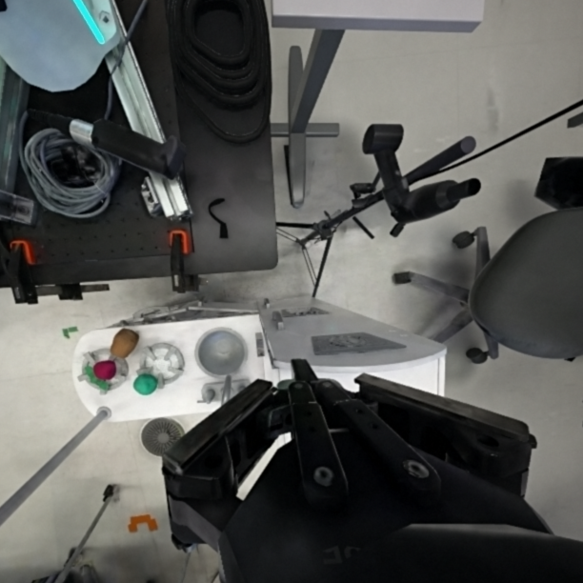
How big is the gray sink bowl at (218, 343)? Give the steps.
Real span ≈ 16.5 cm
Opposite edges: (202, 371), (239, 334)
Span in the image = √((239 − 202)² + (371 − 334)²) = 52 px
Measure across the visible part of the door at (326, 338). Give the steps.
Real span ≈ 26.6 cm
Opposite edges: (266, 338), (427, 338)
Span in the image = 427 − 266 = 161 px
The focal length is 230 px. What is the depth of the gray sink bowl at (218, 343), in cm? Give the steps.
Distance from the camera = focal length × real span / span in the image = 230 × 16.5 / 52 = 73.0 cm
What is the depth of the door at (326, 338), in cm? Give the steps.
Distance from the camera = focal length × real span / span in the image = 230 × 26.6 / 161 = 38.0 cm
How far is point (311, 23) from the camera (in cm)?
44.7
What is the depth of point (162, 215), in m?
0.403
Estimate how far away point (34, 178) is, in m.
0.375
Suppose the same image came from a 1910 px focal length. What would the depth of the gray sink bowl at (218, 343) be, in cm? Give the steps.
Distance from the camera = focal length × real span / span in the image = 1910 × 16.5 / 52 = 606.1 cm
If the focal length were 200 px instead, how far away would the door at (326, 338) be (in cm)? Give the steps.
Distance from the camera = focal length × real span / span in the image = 200 × 26.6 / 161 = 33.0 cm
